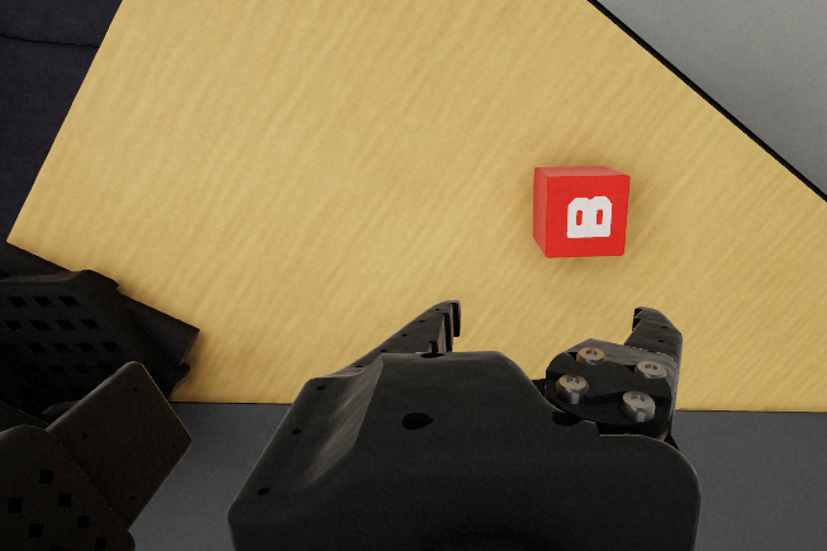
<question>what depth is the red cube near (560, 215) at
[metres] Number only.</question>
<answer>0.177</answer>
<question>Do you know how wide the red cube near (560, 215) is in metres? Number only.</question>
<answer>0.037</answer>
